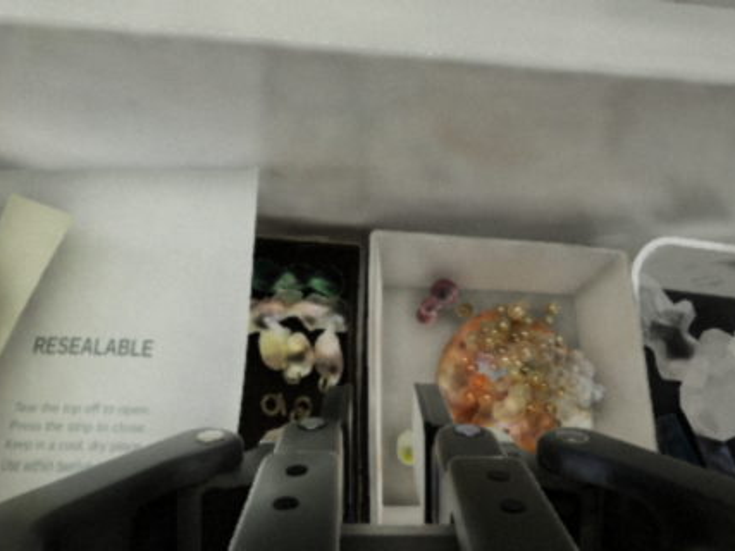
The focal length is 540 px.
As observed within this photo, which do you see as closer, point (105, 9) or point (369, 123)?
point (105, 9)

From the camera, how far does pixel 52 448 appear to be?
145mm

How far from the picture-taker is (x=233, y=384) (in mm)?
165

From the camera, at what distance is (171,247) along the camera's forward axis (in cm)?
16.9

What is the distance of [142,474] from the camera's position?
0.08 meters

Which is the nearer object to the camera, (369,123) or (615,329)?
(369,123)

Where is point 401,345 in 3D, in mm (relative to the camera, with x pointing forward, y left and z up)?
(222, -14, -29)

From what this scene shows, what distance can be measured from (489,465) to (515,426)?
13.6 centimetres

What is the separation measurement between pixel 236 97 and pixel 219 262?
0.180ft

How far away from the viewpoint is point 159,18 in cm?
11.5

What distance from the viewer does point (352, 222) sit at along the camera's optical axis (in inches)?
8.68

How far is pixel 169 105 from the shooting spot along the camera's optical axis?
5.49 inches

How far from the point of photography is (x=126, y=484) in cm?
8.1

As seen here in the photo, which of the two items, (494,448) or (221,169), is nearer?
(494,448)

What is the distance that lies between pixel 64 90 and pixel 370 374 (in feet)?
0.40

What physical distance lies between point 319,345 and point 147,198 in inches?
3.27

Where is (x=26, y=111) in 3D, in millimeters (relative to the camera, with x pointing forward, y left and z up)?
(140, 89, 43)
